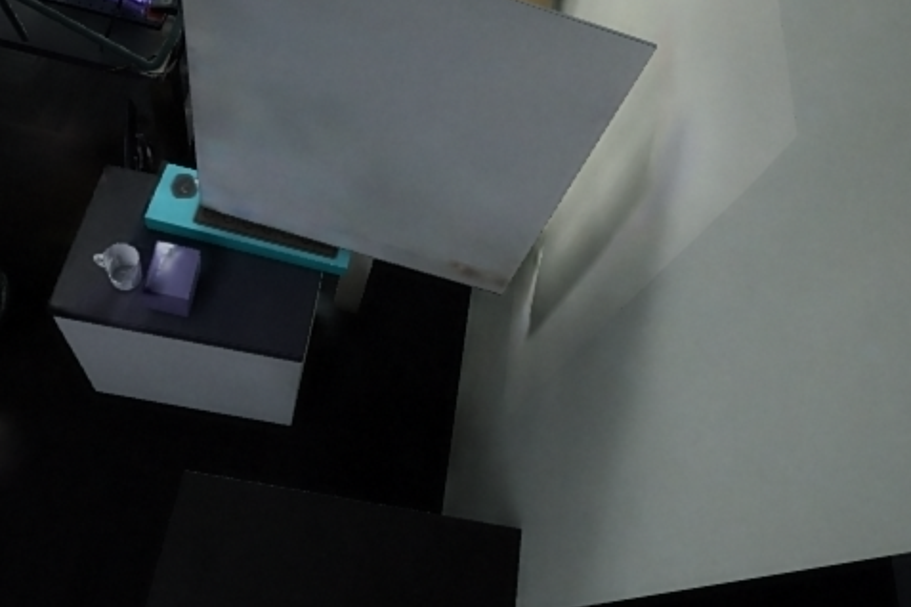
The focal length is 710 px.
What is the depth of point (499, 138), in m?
1.257
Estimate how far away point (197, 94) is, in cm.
131.5
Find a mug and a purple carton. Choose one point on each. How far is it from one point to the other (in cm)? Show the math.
Mug: pixel (117, 262), depth ≈ 155.1 cm
Purple carton: pixel (182, 275), depth ≈ 149.5 cm
Difference in the image plane ≈ 16.4 cm
Depth difference = 155.1 - 149.5 = 5.6 cm
Straight-line distance = √(difference in the image plane² + depth difference²) = √(16.4² + 5.6²) = 17.3 cm
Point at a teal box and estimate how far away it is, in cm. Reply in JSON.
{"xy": [182, 220], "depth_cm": 160.2}
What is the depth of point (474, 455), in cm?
181.2
